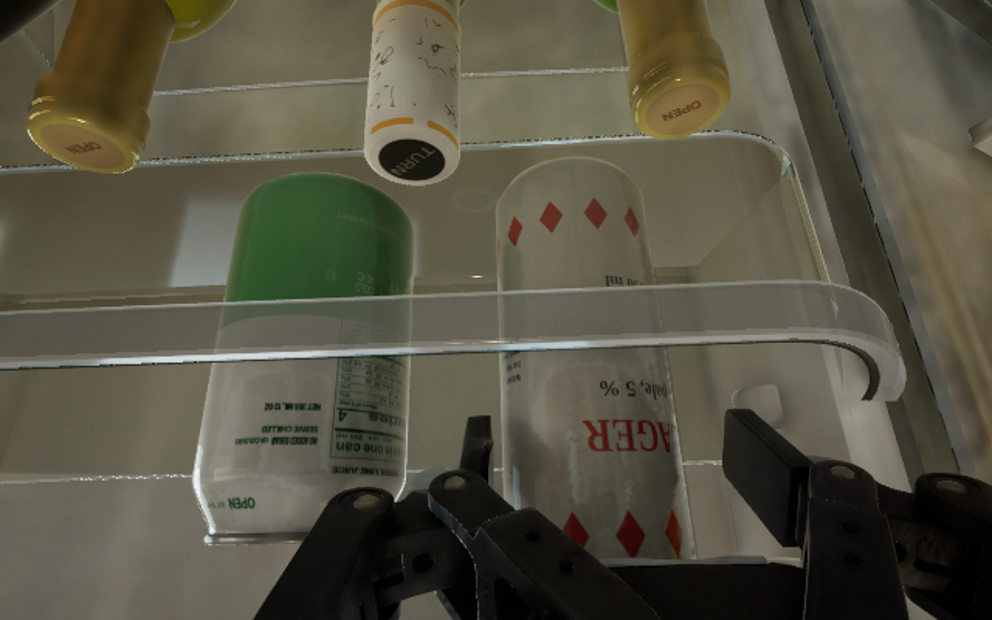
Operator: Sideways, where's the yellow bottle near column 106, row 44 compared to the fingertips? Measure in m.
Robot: 0.155 to the left
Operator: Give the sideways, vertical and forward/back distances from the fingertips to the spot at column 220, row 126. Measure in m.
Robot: 0.212 to the left, 0.121 up, 0.200 forward
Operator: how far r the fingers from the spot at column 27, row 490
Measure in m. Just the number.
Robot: 0.283
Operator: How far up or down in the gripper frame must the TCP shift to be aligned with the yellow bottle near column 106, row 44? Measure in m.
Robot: 0.121 up
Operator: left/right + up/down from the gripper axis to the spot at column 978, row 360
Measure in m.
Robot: 0.224 to the right, 0.010 down
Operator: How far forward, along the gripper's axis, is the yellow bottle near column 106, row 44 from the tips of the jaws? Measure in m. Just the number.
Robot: 0.020
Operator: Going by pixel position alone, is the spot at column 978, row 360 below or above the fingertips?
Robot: above
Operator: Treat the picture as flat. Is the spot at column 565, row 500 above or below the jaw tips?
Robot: below
